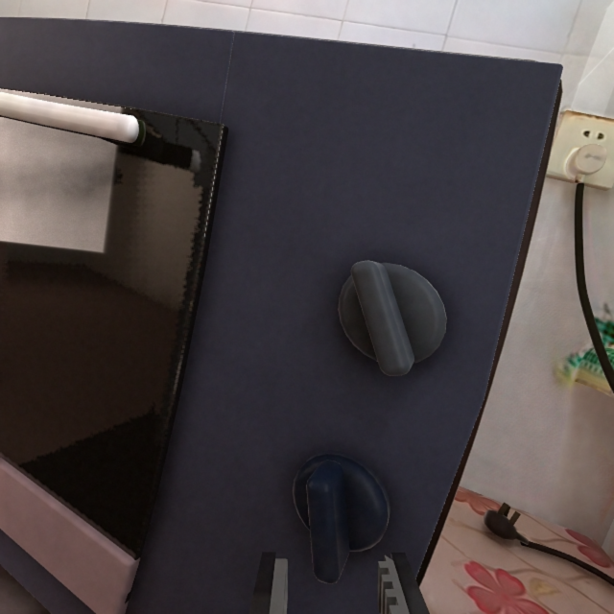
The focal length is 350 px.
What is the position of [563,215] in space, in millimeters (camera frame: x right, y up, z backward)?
(346, 124, -479)

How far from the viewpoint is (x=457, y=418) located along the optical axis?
4.40 inches

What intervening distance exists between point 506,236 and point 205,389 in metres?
0.123

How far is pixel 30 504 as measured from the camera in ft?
0.598

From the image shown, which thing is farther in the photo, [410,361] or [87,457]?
[87,457]

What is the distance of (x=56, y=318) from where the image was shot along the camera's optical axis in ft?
0.569

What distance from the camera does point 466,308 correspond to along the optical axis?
4.31 inches

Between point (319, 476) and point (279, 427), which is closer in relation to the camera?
point (319, 476)

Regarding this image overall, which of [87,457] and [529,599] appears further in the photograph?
[529,599]

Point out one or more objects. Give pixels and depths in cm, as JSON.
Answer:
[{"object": "black cord", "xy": [602, 359], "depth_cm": 35.9}]

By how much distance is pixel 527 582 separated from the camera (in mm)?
360

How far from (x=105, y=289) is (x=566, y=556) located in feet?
1.812

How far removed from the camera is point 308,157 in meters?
0.127

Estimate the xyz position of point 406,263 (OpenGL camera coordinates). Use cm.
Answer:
(3.2, 1.4, -11.6)

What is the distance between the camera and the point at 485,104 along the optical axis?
10.5 cm

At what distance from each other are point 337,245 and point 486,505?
1.709 feet

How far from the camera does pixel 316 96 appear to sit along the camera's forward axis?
125 mm

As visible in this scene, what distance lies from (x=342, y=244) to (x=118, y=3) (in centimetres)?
77.7
